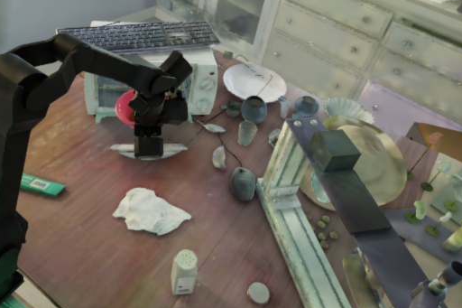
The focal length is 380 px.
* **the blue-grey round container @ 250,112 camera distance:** 113.9 cm
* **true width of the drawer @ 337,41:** 18.4 cm
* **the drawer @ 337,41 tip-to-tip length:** 63.1 cm
